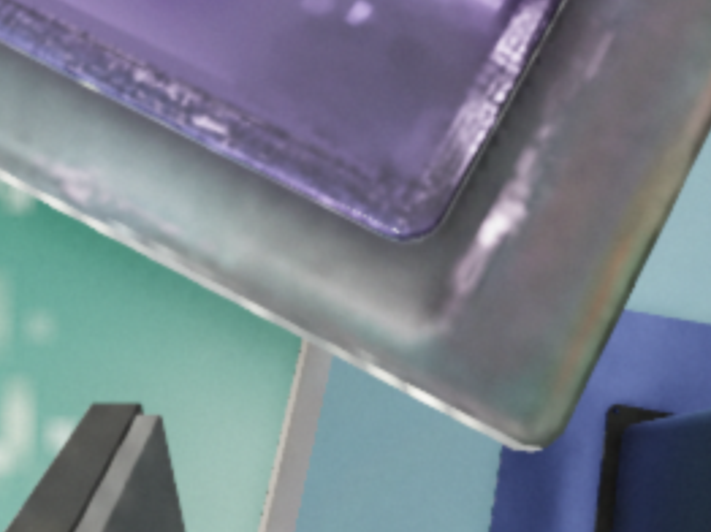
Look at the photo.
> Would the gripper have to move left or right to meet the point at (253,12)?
Left, as far as I can tell.
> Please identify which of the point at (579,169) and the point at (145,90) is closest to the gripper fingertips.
The point at (579,169), it's closer.
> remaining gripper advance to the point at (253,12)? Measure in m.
0.072 m along the approach axis.
